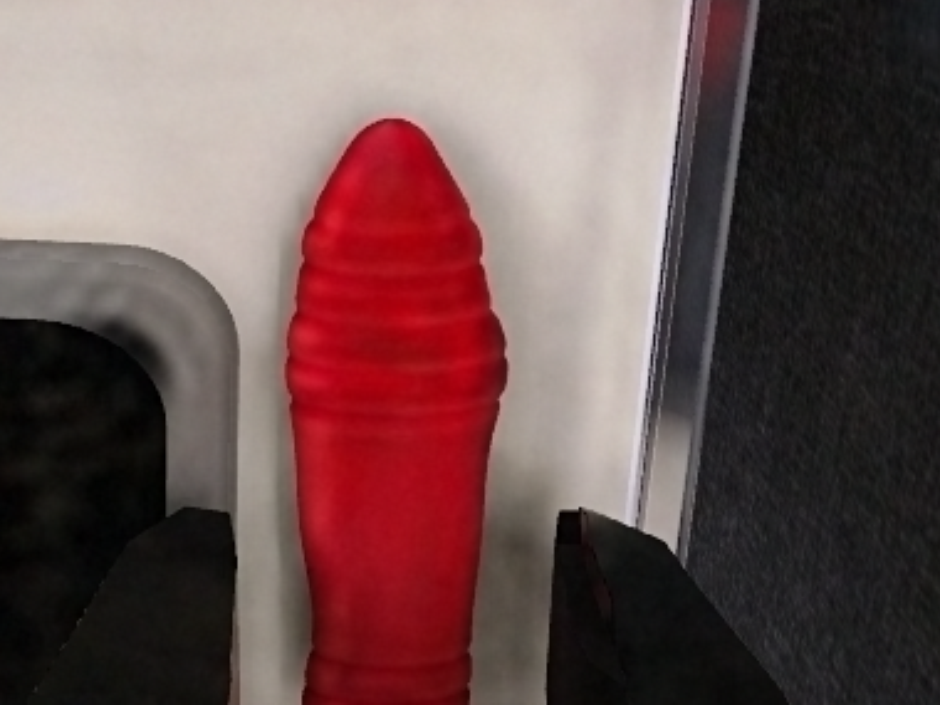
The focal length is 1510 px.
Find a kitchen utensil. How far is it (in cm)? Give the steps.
Position in the image: (394, 246)
Edges: (289, 411), (499, 411)
Span in pixels = 499 - 289 = 210 px
Real span ≈ 2.3 cm
Depth = focal length · real span / span in pixels = 1510 · 2.3 / 210 = 16.5 cm
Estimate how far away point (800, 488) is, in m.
0.49
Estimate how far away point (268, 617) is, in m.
0.19
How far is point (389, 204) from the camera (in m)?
0.16
